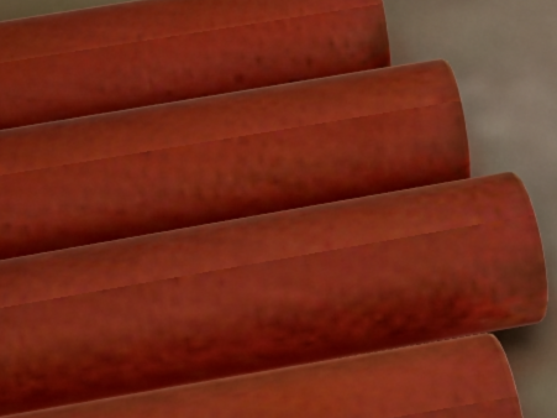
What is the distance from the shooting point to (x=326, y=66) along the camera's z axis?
0.760 ft

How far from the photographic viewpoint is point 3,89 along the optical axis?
0.759ft

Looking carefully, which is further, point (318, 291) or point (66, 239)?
point (66, 239)

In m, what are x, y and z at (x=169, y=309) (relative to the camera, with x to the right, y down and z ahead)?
(-0.016, 0.015, 0.187)

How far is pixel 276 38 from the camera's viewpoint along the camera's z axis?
0.229 meters

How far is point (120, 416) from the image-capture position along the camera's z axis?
17.1cm

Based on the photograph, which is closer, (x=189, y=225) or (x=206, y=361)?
(x=206, y=361)

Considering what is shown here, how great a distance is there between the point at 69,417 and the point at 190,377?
0.083ft

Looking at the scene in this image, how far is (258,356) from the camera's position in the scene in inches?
7.50

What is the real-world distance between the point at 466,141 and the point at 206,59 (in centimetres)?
5.3

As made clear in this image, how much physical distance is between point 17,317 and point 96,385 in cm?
1.6

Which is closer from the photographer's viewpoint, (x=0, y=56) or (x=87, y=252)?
(x=87, y=252)

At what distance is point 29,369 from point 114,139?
1.71 inches

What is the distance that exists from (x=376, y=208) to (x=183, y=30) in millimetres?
61

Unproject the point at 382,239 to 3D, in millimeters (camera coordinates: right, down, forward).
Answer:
(16, 5, 188)

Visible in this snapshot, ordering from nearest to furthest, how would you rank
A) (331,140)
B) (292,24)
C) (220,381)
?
(220,381), (331,140), (292,24)

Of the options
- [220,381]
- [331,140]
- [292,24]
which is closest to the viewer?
[220,381]

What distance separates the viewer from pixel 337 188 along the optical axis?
0.210 m

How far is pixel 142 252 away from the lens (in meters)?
0.192

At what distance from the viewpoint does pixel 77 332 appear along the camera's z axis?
7.36 inches

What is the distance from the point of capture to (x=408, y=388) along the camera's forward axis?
16.8 cm

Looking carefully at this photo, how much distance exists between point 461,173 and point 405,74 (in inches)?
0.76

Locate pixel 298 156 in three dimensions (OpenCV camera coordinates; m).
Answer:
(0.003, -0.009, 0.208)
